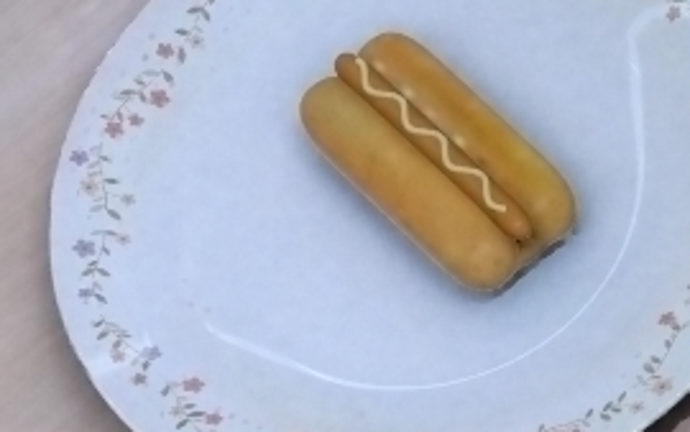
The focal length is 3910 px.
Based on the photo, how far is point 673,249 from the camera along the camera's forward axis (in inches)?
49.79

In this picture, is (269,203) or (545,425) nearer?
(545,425)

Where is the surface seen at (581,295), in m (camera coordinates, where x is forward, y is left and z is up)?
(1.269, -0.076, -0.026)

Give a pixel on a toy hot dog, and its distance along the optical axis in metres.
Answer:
[466, 169], 1.272 metres

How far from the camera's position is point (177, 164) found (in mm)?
1327

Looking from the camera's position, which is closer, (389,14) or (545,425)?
(545,425)

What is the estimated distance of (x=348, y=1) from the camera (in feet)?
4.430

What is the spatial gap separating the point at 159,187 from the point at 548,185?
139 millimetres

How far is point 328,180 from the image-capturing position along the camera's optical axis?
1316 mm

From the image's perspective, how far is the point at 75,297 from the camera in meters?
1.290

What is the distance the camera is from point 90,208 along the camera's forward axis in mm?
1312

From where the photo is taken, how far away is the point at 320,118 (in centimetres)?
130.2

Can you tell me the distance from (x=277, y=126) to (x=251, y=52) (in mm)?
30

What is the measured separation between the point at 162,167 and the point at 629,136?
0.520ft

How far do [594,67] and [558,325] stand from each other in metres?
0.101

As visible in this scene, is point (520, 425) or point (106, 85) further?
point (106, 85)

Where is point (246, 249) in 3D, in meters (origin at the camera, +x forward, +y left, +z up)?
(1.308, 0.033, -0.011)

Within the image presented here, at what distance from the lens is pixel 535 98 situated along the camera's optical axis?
1316 mm
